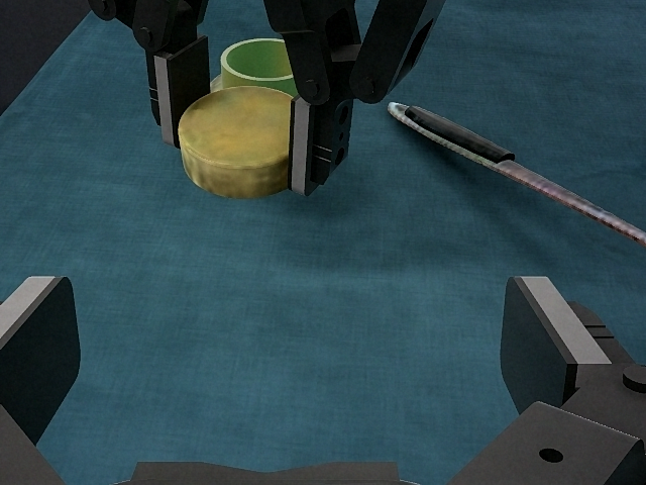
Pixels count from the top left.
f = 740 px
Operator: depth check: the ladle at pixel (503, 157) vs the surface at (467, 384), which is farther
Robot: Looks like the ladle at pixel (503, 157).
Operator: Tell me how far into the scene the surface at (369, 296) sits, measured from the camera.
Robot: 29.9 centimetres, roughly.
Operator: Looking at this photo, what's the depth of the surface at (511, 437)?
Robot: About 8.1 centimetres from the camera.
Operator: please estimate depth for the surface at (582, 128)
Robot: That's 40.4 centimetres.
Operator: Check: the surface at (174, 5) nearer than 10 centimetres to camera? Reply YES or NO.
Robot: NO
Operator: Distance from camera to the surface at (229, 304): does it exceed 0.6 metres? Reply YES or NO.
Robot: NO
